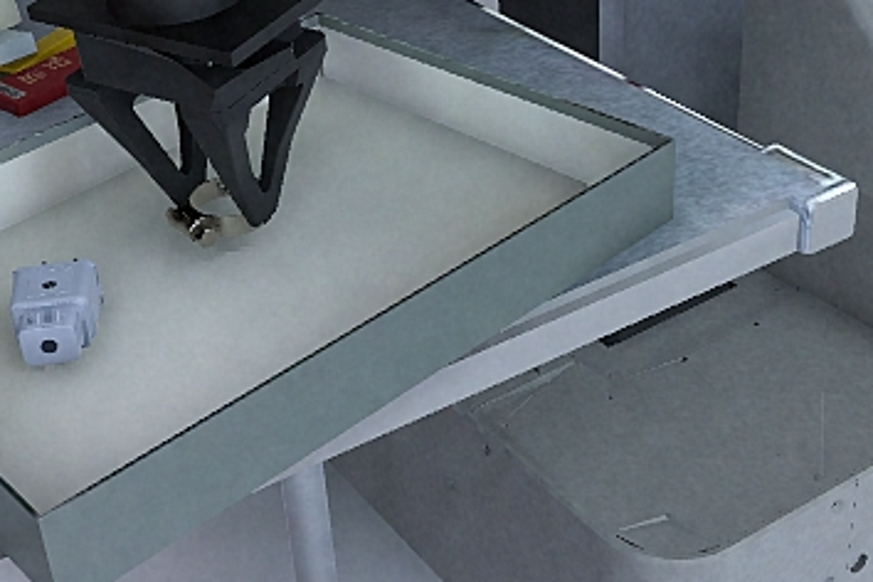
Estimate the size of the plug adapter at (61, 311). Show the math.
Physical size ≈ 3.3 cm
Endpoints: (10, 316), (98, 309)
Size in pixels = √((98 − 10)² + (316 − 309)²) = 88 px
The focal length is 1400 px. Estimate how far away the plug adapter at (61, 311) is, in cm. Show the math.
Depth = focal length × physical size / size in pixels = 1400 × 3.3 / 88 = 52.5 cm
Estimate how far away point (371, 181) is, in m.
0.62
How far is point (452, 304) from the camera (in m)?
0.49
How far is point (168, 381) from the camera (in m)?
0.51
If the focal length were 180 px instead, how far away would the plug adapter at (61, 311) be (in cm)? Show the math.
Depth = focal length × physical size / size in pixels = 180 × 3.3 / 88 = 6.8 cm
